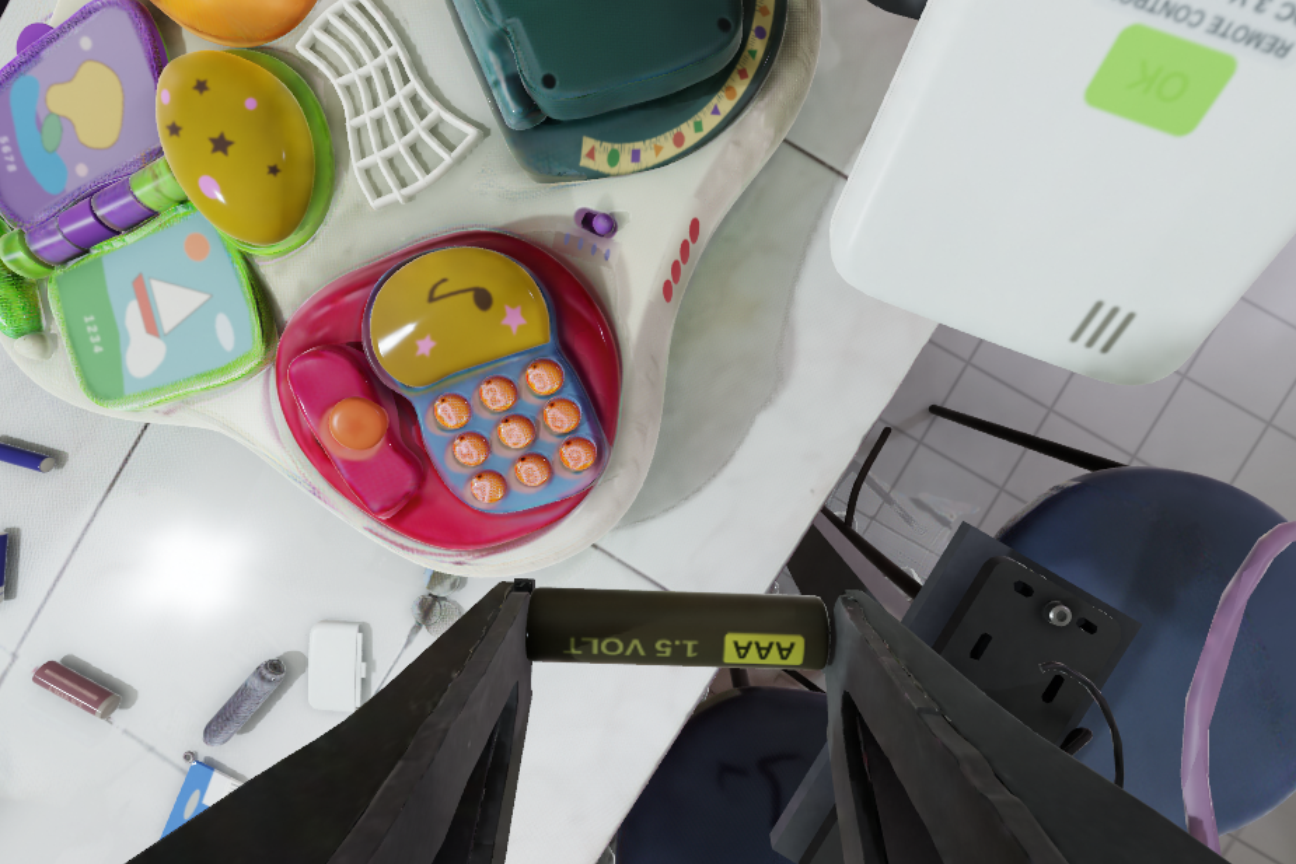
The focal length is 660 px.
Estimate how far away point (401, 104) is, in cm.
29.3
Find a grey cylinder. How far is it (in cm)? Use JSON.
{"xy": [258, 679], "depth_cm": 38.0}
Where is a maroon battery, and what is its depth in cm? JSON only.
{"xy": [58, 678], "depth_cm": 39.1}
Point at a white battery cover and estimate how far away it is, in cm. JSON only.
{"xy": [334, 693], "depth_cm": 38.9}
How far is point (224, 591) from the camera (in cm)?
39.7
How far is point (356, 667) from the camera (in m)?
0.389
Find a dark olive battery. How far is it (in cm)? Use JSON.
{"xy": [760, 621], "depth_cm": 9.2}
